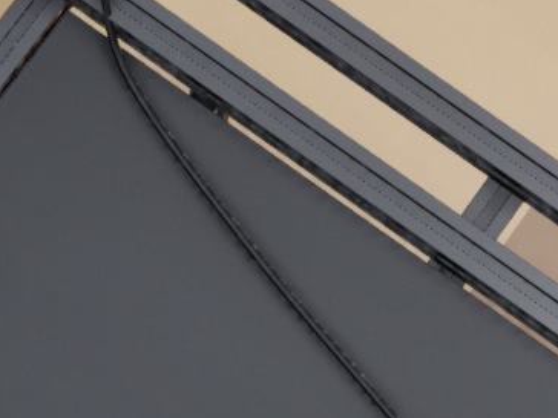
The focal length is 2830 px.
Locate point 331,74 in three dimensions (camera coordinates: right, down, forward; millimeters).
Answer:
(54, -137, 2876)

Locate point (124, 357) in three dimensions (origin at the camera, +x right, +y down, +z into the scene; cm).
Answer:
(-10.4, 10.1, 191.6)

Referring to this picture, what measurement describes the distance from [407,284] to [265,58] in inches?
37.83

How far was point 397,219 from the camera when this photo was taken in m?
1.926

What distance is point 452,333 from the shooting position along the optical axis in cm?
193.6

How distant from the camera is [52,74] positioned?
195.7 cm

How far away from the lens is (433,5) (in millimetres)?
2900

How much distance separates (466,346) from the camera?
1.934 m

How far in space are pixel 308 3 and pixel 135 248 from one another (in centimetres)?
20.8

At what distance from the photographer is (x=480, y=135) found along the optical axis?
194.9 centimetres

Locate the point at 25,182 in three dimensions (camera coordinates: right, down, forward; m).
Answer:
(-0.174, -0.018, 1.938)

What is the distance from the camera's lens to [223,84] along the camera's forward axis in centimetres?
193.9

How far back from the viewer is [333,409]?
6.292 ft

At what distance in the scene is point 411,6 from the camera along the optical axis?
2898mm
